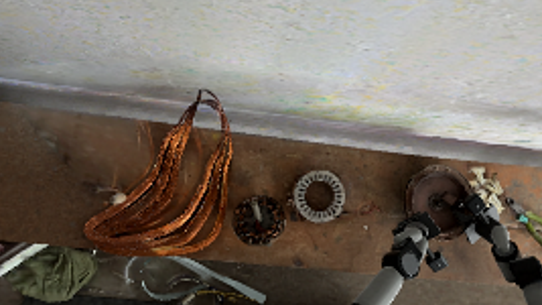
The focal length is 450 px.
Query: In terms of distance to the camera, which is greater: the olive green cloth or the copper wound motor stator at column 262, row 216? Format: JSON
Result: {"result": "olive green cloth"}
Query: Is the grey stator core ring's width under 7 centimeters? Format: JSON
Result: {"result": false}
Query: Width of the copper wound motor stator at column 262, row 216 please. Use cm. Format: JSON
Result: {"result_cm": 14.2}
